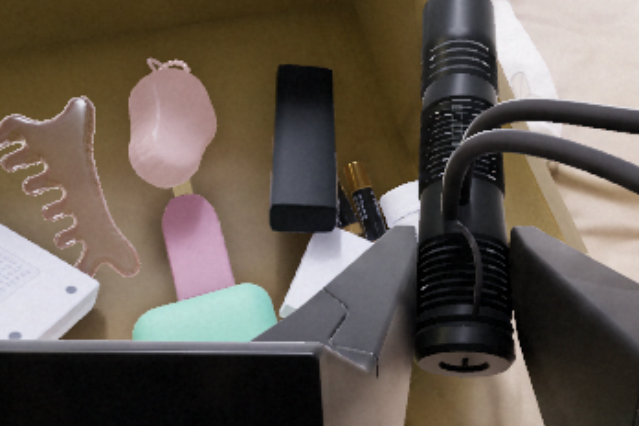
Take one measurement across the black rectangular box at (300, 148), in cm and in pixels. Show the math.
True span ~ 2.6 cm
Edge pixels: (271, 148), (336, 148)
Span in pixels = 336 - 271 = 65 px
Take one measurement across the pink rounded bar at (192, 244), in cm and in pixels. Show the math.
True span ~ 2.3 cm
Edge pixels: (167, 251), (223, 237)
Span in pixels = sqrt((223 - 167)**2 + (251 - 237)**2) = 58 px
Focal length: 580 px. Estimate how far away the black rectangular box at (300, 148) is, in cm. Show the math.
Depth = focal length * true span / span in pixels = 580 * 2.6 / 65 = 23.2 cm
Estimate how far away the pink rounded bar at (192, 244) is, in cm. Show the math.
Depth = focal length * true span / span in pixels = 580 * 2.3 / 58 = 23.0 cm
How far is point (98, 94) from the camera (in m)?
0.261
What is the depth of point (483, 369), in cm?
10.3
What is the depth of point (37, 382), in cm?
3.6
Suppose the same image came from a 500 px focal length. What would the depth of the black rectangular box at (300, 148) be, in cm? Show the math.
Depth = focal length * true span / span in pixels = 500 * 2.6 / 65 = 20.0 cm
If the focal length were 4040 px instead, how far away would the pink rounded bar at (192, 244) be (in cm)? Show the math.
Depth = focal length * true span / span in pixels = 4040 * 2.3 / 58 = 160.2 cm
